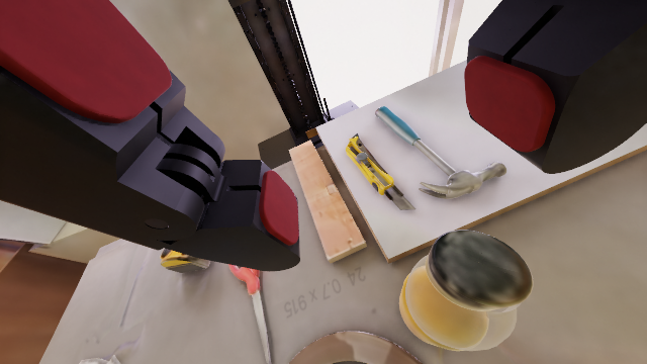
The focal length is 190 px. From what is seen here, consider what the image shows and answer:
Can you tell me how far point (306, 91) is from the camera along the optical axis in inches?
27.82

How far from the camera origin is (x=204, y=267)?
1.069ft

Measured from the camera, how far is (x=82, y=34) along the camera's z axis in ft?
0.13

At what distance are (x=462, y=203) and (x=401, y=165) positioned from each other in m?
0.10

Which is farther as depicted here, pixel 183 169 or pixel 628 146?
pixel 628 146

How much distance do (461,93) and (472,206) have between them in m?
0.28

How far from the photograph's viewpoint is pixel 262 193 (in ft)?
0.26

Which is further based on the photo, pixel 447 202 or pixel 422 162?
pixel 422 162

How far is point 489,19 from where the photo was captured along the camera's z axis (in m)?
0.06

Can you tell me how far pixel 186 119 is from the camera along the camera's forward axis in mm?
71

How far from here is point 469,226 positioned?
0.25 m

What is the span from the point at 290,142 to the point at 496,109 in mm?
835

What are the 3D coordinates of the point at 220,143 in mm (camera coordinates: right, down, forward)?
(-46, -17, 84)

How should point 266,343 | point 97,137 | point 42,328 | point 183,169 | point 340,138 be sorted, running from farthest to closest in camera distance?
point 42,328
point 340,138
point 266,343
point 183,169
point 97,137

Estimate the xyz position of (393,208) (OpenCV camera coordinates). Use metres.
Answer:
(0.105, 0.040, 0.281)

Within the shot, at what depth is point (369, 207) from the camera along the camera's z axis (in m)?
0.29

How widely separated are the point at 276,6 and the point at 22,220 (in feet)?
4.17
